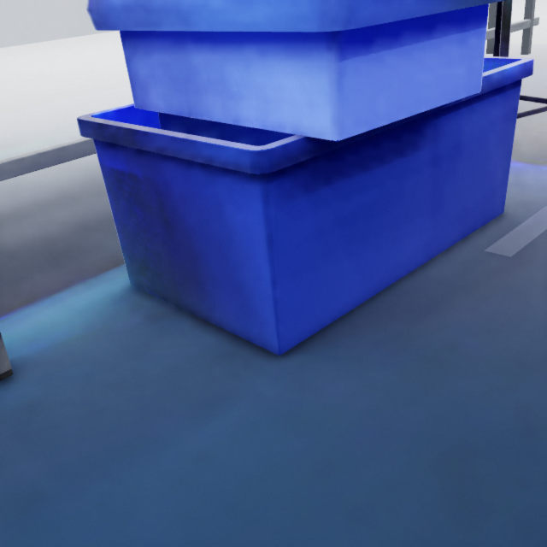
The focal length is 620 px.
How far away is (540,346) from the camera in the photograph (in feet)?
3.00

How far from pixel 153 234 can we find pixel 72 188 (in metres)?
0.87

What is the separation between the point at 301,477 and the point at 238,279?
327 millimetres

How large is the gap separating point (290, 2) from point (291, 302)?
41.4 cm

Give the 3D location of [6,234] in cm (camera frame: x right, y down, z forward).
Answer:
(-65.2, -9.5, 152.3)

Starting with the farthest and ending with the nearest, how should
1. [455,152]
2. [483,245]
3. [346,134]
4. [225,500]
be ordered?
1. [483,245]
2. [455,152]
3. [346,134]
4. [225,500]

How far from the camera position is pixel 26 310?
1151 millimetres

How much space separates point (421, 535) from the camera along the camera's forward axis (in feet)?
2.08

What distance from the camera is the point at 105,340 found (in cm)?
103.1

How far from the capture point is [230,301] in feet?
3.22

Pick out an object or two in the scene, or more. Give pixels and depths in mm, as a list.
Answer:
- blue crate (302, 268): 921 mm

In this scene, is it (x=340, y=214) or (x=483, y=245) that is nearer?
(x=340, y=214)

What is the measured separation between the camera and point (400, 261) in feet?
3.68

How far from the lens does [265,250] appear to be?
865 millimetres

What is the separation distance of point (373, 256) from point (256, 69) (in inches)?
14.97

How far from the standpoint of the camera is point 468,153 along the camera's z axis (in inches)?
46.75

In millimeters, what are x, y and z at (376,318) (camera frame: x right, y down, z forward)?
(169, 74, 1025)

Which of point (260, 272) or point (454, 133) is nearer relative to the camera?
point (260, 272)
